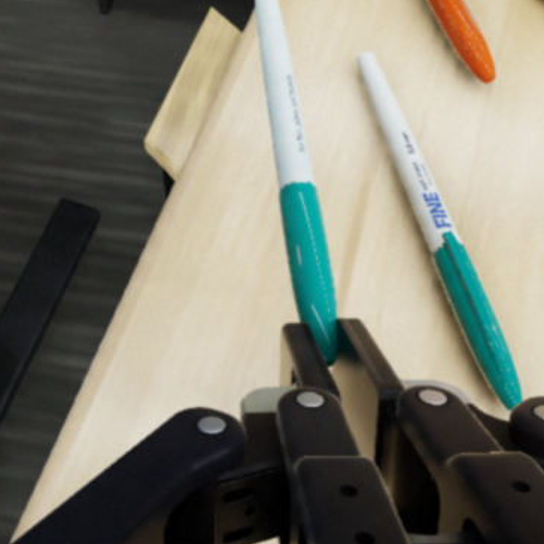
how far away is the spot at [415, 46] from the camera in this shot ~26.9 centimetres
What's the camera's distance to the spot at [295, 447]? ~10.9 centimetres
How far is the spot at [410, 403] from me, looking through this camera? ~12.4 centimetres
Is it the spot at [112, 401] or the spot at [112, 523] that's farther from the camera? the spot at [112, 401]
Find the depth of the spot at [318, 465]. ~9.8 centimetres
